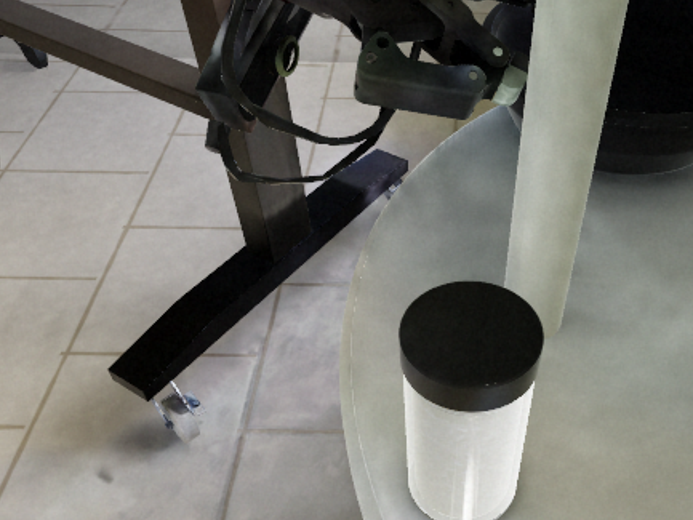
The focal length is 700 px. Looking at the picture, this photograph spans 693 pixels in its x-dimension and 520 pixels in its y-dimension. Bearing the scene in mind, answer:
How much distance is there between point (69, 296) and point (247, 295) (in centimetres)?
37.9

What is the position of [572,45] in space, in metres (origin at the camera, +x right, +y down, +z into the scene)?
(0.072, -0.068, 0.223)

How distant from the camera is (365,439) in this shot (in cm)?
28.7

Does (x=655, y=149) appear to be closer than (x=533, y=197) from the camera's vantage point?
No

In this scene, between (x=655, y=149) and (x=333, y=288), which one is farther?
(x=333, y=288)

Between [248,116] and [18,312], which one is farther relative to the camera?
[18,312]

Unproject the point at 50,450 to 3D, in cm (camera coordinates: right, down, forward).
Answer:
(-41.2, 27.2, 103.2)

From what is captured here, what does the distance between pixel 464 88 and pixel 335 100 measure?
4.539ft

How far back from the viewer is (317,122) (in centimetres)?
161.4

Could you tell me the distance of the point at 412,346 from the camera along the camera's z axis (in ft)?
0.67

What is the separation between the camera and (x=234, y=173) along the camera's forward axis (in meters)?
0.40

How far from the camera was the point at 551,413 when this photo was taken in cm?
28.7

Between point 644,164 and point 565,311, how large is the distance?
115 millimetres

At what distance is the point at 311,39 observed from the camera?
1.91m

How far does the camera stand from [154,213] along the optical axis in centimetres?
141.5

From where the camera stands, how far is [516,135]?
0.44m

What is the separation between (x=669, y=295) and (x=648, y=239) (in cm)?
4.3

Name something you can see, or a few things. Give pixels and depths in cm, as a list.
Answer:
- small jar (455, 450): 21.5 cm
